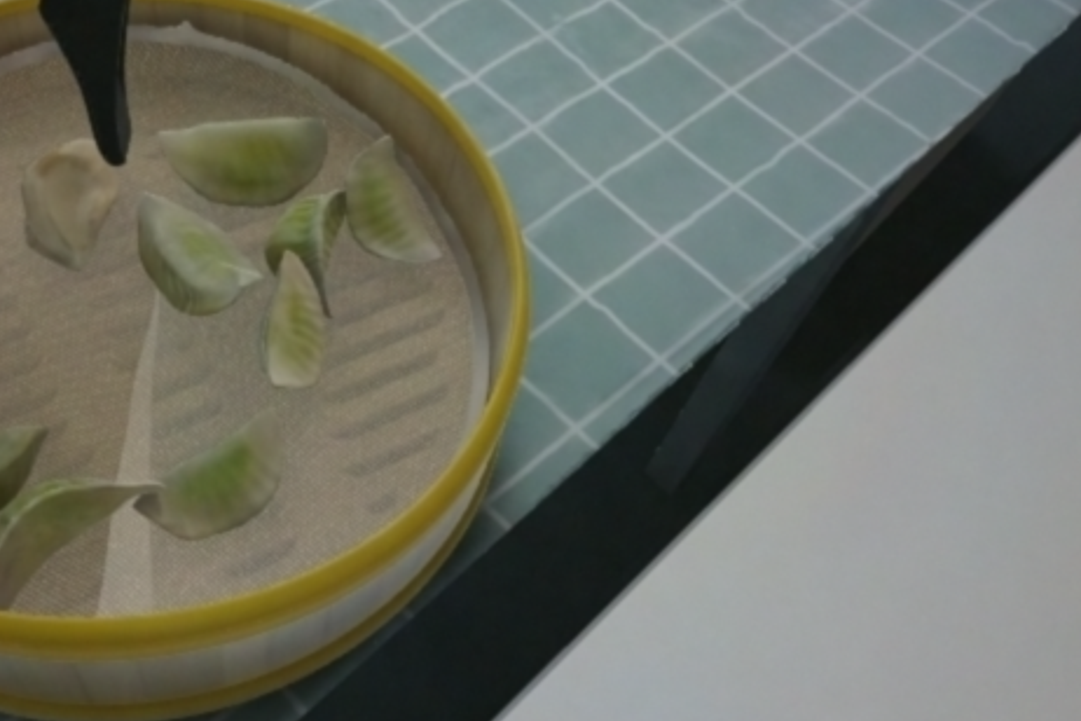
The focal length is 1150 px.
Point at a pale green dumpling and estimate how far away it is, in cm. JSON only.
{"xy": [207, 277], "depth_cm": 38.7}
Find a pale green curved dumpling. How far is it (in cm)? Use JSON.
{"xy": [253, 158], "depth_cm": 42.7}
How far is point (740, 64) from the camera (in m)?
0.55
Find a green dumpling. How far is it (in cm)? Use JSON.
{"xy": [237, 476], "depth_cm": 35.8}
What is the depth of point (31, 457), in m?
0.36
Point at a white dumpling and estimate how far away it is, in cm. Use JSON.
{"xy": [64, 209], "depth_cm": 40.5}
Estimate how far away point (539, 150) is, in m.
0.50
